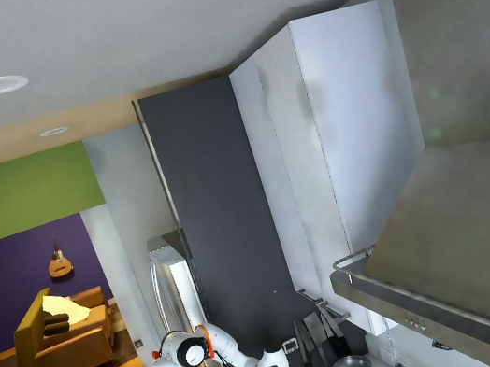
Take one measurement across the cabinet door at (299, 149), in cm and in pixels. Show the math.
True span ≈ 106.3 cm
Edges: (270, 40), (346, 319)
Span in pixels = sqrt((346 - 270)^2 + (319 - 40)^2) = 289 px
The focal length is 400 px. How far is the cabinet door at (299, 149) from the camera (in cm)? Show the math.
Distance = focal length * true span / span in pixels = 400 * 106.3 / 289 = 147.1 cm
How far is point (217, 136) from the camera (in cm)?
178.2
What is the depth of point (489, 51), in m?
0.785
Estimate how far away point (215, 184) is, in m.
1.798
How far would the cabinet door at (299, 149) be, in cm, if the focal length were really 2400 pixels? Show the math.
Distance = focal length * true span / span in pixels = 2400 * 106.3 / 289 = 882.8 cm
